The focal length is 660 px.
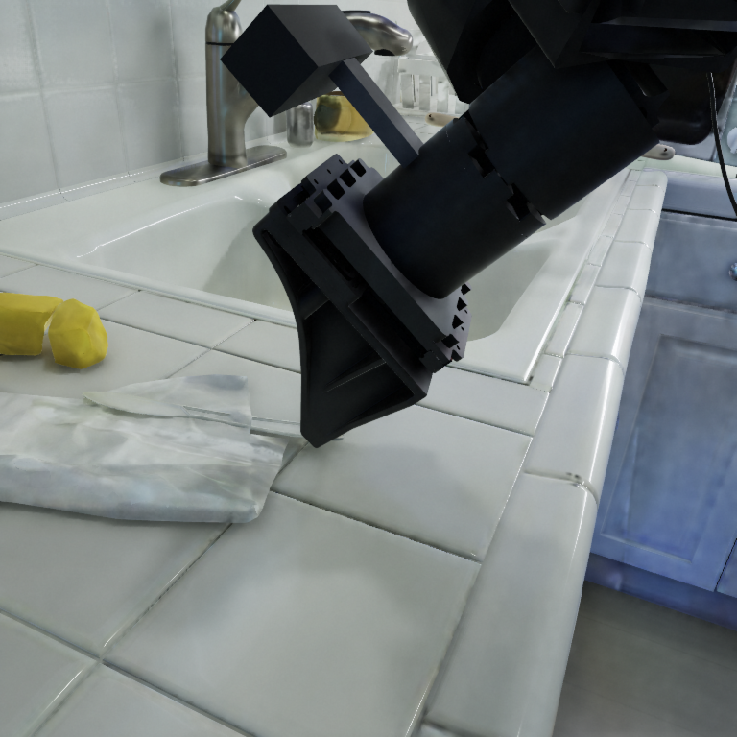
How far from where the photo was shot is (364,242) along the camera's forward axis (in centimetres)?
25.8

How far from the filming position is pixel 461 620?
0.871 ft

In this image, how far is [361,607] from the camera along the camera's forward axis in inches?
10.48

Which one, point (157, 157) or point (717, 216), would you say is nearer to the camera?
point (157, 157)

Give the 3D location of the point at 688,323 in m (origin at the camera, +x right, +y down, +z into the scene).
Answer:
(0.561, -0.078, 1.164)

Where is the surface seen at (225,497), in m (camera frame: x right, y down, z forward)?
(-0.065, 0.059, 0.302)

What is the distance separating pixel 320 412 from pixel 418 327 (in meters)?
0.078

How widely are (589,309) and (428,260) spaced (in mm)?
330

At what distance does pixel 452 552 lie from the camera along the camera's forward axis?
299mm

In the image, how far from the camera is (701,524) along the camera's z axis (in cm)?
132.2

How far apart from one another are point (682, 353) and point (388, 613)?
1089mm

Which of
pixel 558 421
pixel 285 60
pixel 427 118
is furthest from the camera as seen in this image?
pixel 427 118

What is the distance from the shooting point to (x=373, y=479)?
33.9cm

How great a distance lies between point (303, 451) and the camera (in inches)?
14.08

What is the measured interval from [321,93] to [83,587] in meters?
0.229

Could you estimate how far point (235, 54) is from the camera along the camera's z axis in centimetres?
22.8

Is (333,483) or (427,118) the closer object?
(333,483)
